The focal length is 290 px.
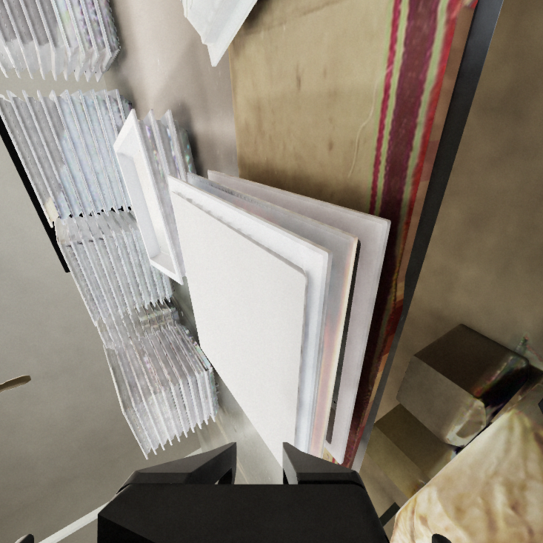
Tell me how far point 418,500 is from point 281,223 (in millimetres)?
682

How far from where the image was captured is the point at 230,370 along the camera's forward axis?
0.846 feet

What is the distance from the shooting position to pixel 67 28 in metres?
0.47

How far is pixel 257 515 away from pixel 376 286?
11.0 cm

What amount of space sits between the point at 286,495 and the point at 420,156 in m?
0.15

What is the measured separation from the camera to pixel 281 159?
22.5 cm

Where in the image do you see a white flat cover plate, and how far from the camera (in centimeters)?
(235, 335), 21.6 centimeters

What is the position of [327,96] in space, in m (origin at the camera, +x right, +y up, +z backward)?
(0.032, 0.097, -0.174)

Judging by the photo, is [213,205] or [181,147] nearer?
[213,205]

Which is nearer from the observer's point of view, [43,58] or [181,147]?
[181,147]

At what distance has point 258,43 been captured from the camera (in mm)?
212

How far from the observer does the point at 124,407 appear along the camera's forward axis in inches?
20.89

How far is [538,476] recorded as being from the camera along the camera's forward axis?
1.709 ft

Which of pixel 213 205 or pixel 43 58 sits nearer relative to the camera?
pixel 213 205

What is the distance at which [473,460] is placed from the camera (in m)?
0.56

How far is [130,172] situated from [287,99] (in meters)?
0.39

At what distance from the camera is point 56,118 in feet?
1.66

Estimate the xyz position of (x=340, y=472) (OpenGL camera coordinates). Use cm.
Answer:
(2.0, -6.0, -7.8)
